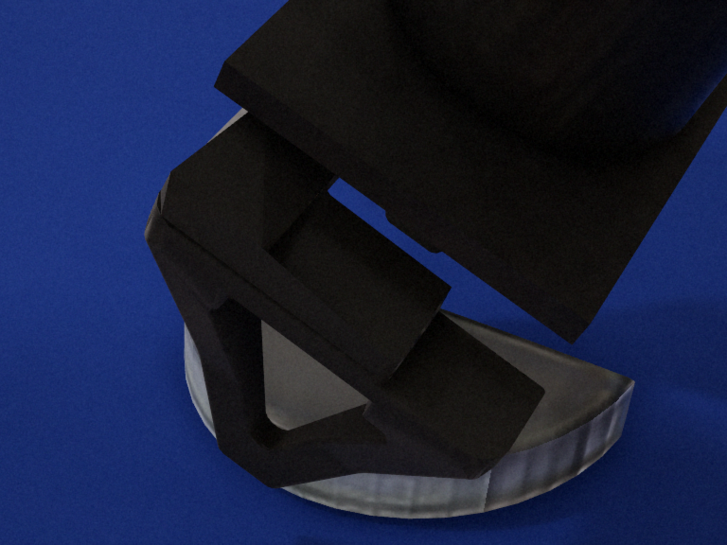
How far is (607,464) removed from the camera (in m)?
0.346

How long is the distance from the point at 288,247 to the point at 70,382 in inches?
5.31

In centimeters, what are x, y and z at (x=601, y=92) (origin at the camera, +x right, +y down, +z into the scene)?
(3.5, -2.7, 23.3)

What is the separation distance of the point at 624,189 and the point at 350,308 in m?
0.046

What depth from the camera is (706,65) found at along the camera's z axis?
23.4cm

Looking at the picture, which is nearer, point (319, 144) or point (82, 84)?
point (319, 144)

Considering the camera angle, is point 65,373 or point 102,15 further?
point 102,15

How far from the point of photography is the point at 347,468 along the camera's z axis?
284 mm

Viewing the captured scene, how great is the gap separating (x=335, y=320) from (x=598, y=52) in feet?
0.182

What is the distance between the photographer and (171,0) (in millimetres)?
499

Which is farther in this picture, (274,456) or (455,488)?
(455,488)

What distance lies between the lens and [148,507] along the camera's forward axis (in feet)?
1.093

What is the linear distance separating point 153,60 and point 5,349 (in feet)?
0.431

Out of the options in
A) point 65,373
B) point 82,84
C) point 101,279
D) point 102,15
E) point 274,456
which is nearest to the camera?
point 274,456

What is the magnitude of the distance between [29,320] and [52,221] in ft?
0.128

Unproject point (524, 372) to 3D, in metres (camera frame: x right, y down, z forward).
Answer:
(0.034, 0.021, 0.338)

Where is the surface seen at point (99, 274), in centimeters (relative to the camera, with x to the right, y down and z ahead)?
(-6.6, 0.1, 39.3)

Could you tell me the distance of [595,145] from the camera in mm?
243

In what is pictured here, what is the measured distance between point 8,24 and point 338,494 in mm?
226

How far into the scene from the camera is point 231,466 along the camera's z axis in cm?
34.3

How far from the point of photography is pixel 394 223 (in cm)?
36.0

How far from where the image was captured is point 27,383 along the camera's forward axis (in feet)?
1.187

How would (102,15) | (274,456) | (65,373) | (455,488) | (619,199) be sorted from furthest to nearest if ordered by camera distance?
(102,15), (65,373), (455,488), (274,456), (619,199)
